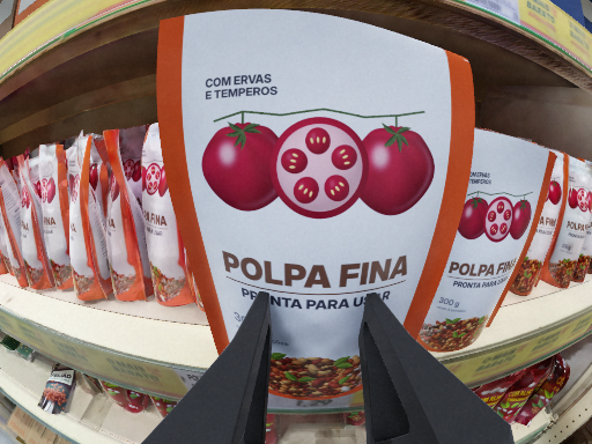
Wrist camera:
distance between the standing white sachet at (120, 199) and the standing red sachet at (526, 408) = 79.0 centimeters.
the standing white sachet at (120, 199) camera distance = 20.2 centimeters.
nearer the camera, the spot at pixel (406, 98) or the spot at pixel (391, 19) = The spot at pixel (406, 98).
